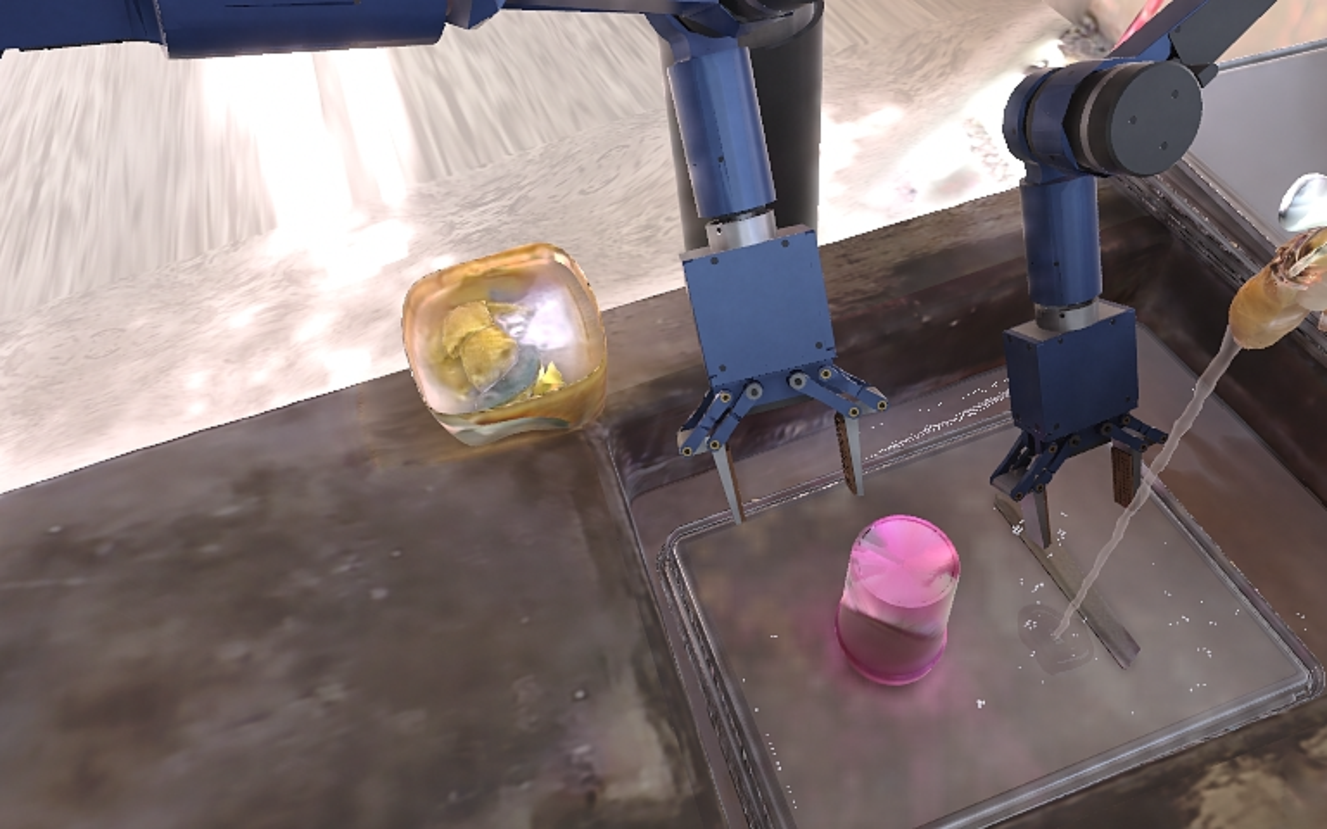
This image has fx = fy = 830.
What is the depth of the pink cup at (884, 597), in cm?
60.3
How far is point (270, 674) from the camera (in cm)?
65.5
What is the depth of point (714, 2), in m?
0.413
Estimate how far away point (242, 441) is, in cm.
81.4
